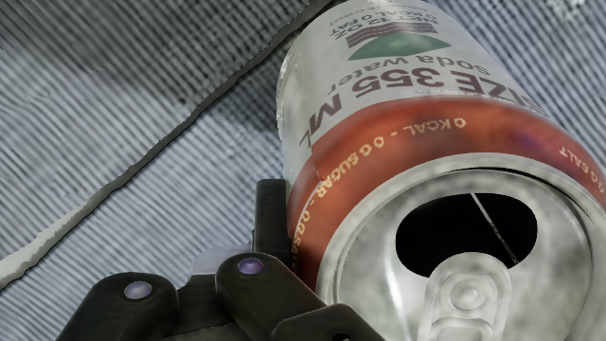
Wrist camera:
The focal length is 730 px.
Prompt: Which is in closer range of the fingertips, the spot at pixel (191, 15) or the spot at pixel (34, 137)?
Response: The spot at pixel (191, 15)

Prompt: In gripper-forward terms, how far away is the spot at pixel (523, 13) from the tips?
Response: 94 mm

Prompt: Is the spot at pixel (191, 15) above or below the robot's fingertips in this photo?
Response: Above

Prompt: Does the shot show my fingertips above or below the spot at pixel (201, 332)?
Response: Above

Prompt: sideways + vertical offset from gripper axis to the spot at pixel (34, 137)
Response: Left 120 mm and down 16 mm

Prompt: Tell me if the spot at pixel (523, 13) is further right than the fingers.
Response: Yes

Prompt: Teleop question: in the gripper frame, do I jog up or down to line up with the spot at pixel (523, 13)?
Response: Up

